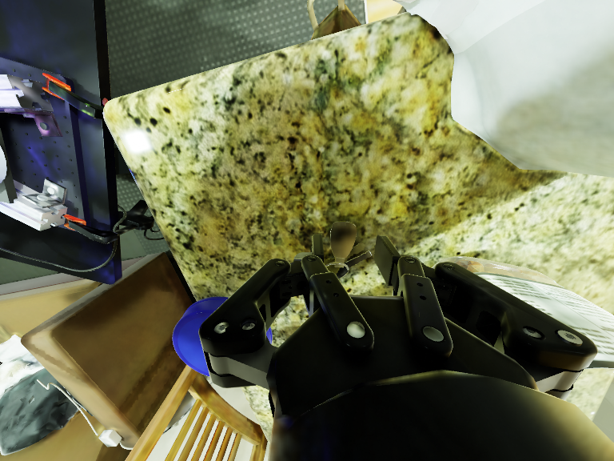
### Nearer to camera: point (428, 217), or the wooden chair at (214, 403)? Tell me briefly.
Point (428, 217), I think.

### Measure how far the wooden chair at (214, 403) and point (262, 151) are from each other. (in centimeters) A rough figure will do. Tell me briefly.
They're about 95 cm apart.

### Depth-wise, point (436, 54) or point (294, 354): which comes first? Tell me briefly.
Point (294, 354), it seems.

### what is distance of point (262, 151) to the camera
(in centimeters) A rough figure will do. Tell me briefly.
Approximately 18 cm.

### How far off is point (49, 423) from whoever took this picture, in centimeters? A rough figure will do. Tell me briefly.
It's 93 cm away.

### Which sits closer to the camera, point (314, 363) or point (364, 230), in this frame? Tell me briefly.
Looks like point (314, 363).

